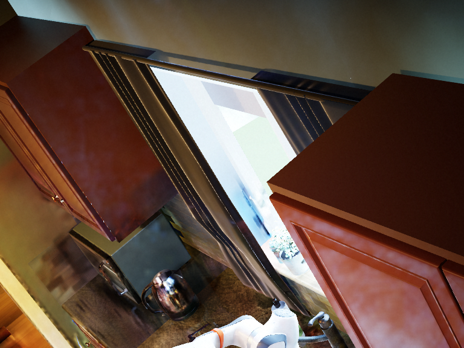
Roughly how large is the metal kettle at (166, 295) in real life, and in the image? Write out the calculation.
Actual size ≈ 22.8 cm
Opposite edges: (155, 276), (182, 320)
Size in pixels = √((182 − 155)² + (320 − 276)²) = 52 px
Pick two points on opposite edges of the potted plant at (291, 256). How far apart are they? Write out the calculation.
Actual size ≈ 20.1 cm
Opposite edges: (273, 229), (303, 273)
Size in pixels = √((303 − 273)² + (273 − 229)²) = 53 px
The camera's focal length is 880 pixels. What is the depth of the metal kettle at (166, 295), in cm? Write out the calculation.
Distance = focal length × actual size ÷ size in pixels = 880 × 22.8 ÷ 52 = 385.8 cm
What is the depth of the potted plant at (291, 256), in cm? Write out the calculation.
Distance = focal length × actual size ÷ size in pixels = 880 × 20.1 ÷ 53 = 333.7 cm
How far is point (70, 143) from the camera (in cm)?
336.0
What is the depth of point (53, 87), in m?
3.280
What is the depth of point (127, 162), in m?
3.499
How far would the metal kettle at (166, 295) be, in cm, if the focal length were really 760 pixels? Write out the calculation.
Distance = focal length × actual size ÷ size in pixels = 760 × 22.8 ÷ 52 = 333.2 cm
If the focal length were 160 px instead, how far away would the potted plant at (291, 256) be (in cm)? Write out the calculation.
Distance = focal length × actual size ÷ size in pixels = 160 × 20.1 ÷ 53 = 60.7 cm
